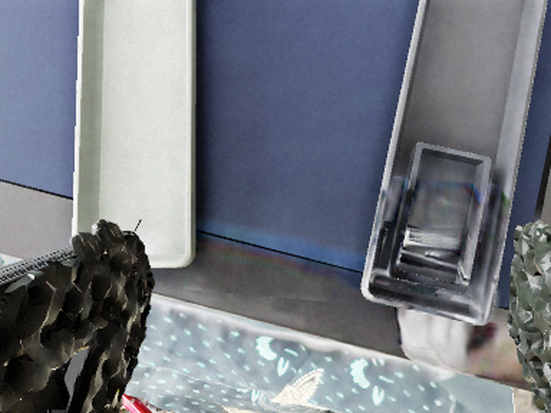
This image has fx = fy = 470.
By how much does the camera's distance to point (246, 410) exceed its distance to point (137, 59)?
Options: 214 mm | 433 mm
214 mm
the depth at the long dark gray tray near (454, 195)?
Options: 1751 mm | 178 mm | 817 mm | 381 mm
178 mm
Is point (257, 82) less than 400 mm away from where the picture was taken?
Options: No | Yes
Yes
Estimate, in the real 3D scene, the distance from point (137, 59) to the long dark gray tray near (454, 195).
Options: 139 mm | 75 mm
139 mm
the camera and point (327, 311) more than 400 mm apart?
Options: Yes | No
No
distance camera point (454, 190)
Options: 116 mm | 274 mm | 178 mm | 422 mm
178 mm
